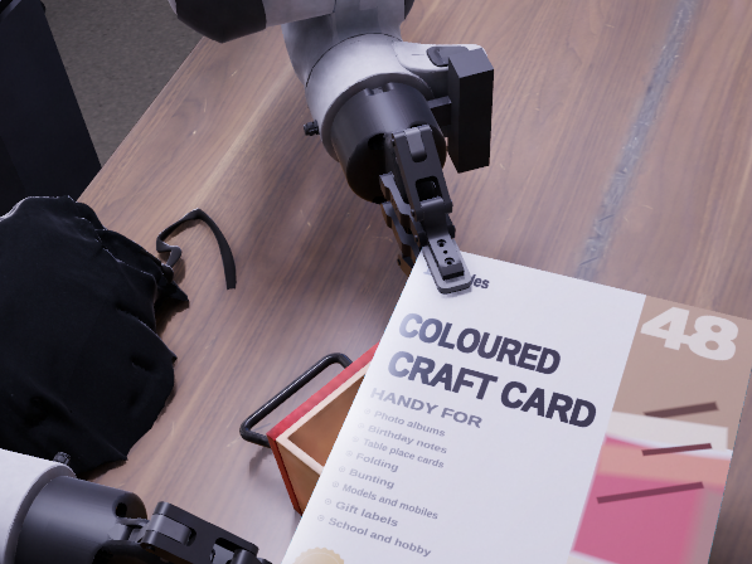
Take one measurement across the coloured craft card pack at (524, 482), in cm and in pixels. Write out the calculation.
True size ≈ 21.4 cm
Edges: (346, 418), (711, 549)
Apparent size = √((711 - 346)² + (549 - 418)²) = 388 px
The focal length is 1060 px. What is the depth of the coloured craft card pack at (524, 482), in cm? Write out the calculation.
Depth = focal length × true size / apparent size = 1060 × 21.4 / 388 = 58.5 cm
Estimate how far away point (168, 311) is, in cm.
90.2
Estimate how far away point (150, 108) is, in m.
1.064
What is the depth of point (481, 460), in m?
0.608
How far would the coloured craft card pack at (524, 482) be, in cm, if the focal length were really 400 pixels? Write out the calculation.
Depth = focal length × true size / apparent size = 400 × 21.4 / 388 = 22.1 cm
